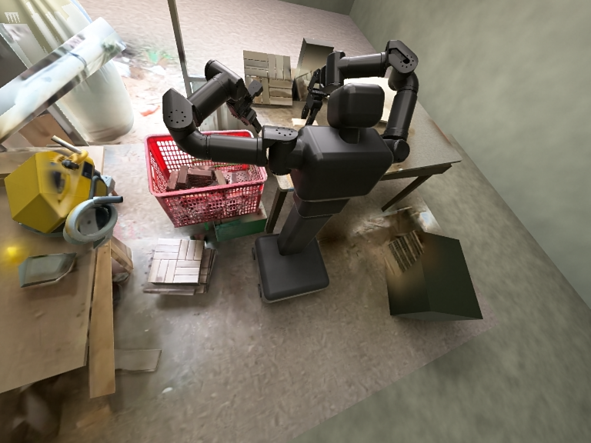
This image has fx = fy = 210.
- Tell me how far into the scene the red crate at (151,144) sits, measured from the camera.
- 1.216 m
- depth from camera for the dark box at (423,287)
- 1.458 m
- Between point (445,282) and point (412,82), which is further from where the shot was taken?
- point (445,282)
- distance from camera to point (328,201)?
- 0.877 m
- Depth-wise, which is further back, point (123,368) or point (322,194)?
- point (123,368)
- I want to know how far the dark box at (423,287) is from the red crate at (151,144).
- 1.972 m
- Based on this photo, what's the distance between point (123,368) and point (403,155)?
- 1.797 m
